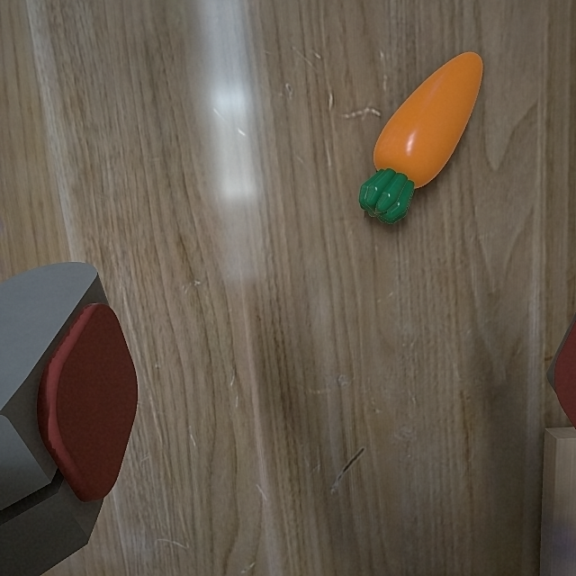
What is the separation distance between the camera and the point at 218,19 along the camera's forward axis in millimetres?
193

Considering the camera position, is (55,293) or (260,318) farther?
(260,318)

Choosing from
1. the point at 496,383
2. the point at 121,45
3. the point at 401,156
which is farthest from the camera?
the point at 496,383

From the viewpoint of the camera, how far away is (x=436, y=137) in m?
0.163

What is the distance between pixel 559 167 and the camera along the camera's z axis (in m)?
0.196

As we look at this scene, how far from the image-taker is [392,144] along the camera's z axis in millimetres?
168

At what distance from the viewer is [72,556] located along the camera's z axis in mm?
258

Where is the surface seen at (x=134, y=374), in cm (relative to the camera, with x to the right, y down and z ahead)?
(-3.7, 2.1, 8.3)

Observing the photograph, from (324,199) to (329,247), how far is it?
0.028 meters

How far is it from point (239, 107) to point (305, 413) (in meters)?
0.193

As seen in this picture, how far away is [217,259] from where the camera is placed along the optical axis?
8.47 inches

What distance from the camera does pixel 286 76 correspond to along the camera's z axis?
0.643 ft

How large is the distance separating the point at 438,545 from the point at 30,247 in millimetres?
336

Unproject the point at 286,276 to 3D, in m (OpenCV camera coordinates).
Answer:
(-0.001, -0.007, 0.214)

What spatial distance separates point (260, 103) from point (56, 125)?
4.85 inches

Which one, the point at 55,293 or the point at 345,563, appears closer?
the point at 55,293

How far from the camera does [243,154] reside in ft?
0.669
